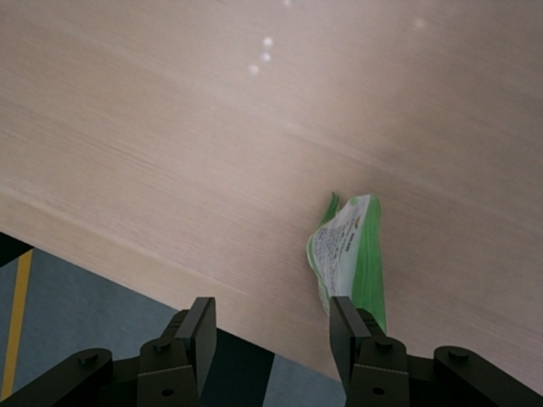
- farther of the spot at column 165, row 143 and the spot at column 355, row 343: The spot at column 165, row 143
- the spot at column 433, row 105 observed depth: 31.1 centimeters
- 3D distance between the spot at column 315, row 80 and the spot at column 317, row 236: 13.1 centimeters
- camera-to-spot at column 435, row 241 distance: 35.1 centimeters
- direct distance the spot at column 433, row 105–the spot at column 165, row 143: 24.2 centimeters
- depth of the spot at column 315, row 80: 32.1 centimeters
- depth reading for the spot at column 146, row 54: 33.9 centimeters
